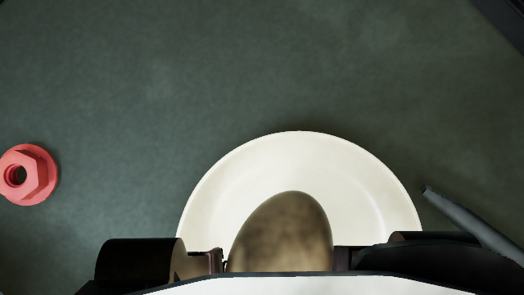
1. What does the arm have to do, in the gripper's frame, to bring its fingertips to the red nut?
13.1 centimetres to the left; 4.4 centimetres up; 4.8 centimetres forward.
